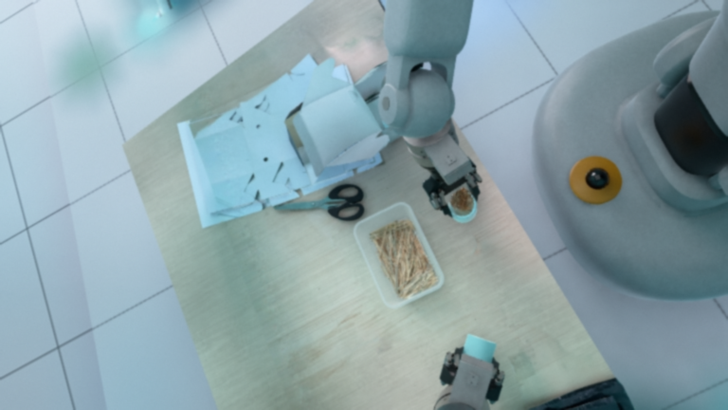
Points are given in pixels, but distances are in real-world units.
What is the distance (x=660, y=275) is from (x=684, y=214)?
121 mm

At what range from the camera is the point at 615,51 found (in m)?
1.017

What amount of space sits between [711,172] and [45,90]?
6.229 ft

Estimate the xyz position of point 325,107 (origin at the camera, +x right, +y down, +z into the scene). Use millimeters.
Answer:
(-77, -195, 993)

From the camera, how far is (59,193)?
1.575m

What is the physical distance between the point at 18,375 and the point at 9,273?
31.4 cm

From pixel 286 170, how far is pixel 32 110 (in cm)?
115.0

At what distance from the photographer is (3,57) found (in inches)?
69.23

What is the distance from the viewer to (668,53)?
799 millimetres

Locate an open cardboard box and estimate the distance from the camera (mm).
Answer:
(345,115), 986 mm

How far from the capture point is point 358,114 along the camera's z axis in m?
0.989

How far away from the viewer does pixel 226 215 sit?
1.094 metres

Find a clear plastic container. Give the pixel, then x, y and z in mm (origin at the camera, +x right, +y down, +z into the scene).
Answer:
[394,212], at (60, 14, 965)

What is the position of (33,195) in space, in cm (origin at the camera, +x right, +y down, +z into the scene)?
(-106.5, -3.2, 159.5)

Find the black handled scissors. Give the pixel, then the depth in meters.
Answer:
(332, 208), 1.034 meters

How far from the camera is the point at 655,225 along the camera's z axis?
92.0 centimetres

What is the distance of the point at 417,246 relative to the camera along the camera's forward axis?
0.964 meters

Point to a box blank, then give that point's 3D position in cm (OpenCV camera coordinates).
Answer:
[247,151], at (-26.0, -12.0, 110.8)

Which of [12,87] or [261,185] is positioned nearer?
[261,185]

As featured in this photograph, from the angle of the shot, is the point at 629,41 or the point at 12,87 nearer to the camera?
the point at 629,41

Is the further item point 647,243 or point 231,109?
point 231,109
